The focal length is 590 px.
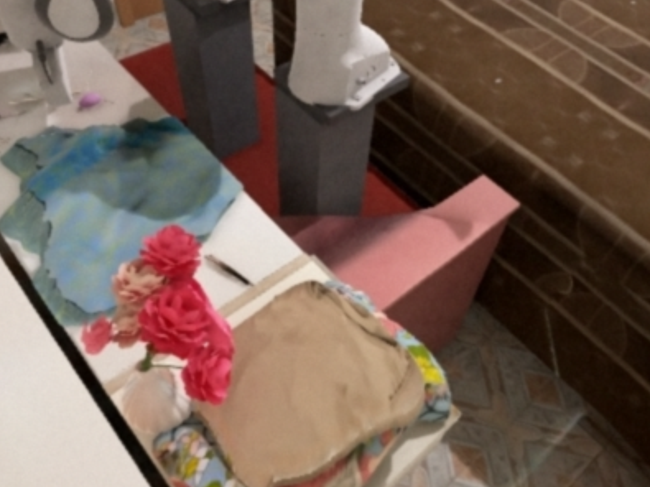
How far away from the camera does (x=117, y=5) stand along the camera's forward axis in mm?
2641

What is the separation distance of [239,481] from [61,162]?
560mm

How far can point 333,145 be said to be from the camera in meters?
1.15

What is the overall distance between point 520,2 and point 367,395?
1447 millimetres

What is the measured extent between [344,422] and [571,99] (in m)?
1.13

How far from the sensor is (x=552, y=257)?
1367 mm

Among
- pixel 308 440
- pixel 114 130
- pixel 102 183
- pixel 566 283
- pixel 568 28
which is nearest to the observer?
pixel 308 440

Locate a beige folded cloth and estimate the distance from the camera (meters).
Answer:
[301,389], 0.682 meters

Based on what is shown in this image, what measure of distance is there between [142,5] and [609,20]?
6.640 feet

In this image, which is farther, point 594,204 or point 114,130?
point 594,204

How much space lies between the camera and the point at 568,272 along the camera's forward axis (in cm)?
134.8

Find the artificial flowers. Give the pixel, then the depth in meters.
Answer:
[162, 306], 0.620 meters

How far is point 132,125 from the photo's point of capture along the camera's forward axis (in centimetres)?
103.5

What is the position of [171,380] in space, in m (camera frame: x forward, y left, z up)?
(0.692, 0.172, -0.156)

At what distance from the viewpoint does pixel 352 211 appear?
1.39m

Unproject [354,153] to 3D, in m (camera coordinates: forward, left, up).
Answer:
(1.220, -0.063, 0.188)

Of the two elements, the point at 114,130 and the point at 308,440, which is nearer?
the point at 308,440

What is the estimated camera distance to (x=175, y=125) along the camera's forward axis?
104.4 cm

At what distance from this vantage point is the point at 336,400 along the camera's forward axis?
675mm
